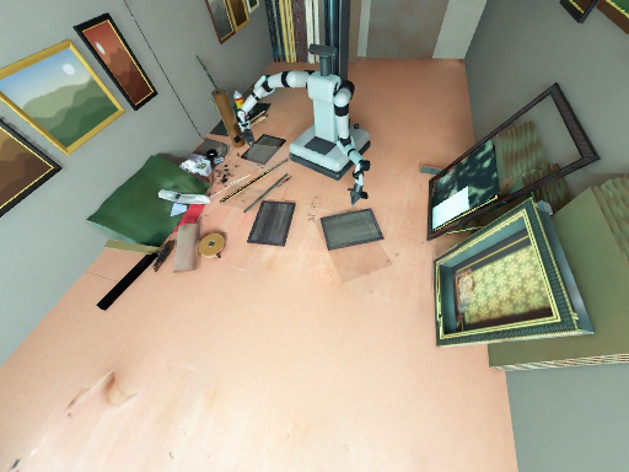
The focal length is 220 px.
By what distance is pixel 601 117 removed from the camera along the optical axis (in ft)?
2.58

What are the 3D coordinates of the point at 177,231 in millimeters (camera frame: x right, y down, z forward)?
(-961, -30, 1577)

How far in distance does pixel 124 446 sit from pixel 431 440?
1.28 metres

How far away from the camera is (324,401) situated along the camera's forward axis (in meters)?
0.99

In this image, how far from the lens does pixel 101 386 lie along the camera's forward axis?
1091 millimetres

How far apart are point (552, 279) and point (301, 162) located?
5.025ft

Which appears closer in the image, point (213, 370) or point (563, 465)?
point (563, 465)

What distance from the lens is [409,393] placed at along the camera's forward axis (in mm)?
980

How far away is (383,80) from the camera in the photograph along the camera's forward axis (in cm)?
254.5

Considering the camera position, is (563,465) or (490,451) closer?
(563,465)

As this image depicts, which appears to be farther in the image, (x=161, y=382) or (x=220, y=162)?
(x=220, y=162)

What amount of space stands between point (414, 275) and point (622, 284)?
2.422 feet

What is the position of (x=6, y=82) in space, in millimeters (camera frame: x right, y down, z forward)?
(-1397, -694, 1020)

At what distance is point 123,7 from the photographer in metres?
1.38

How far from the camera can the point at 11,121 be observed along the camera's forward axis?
1.06m

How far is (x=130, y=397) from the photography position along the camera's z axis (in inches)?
41.59

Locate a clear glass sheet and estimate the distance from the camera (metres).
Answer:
(364, 248), 1.367 metres

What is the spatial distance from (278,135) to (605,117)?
6.481 feet
